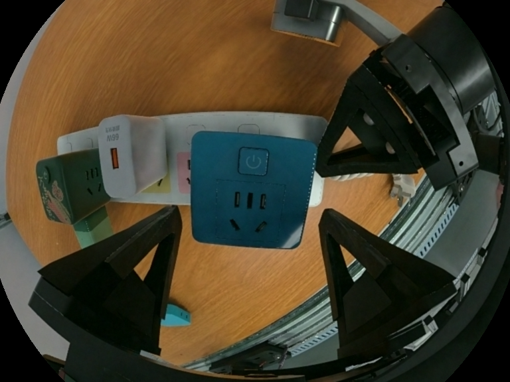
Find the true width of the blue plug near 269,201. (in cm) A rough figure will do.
I'd put it at 6 cm.

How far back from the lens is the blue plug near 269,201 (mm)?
I'd estimate 91 mm.

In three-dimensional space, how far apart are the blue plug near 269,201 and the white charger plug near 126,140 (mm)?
That's roughly 88 mm.

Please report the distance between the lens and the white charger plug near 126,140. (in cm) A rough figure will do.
Roughly 9 cm from the viewpoint.

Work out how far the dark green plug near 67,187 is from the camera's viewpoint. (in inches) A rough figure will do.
Its depth is about 3 in.

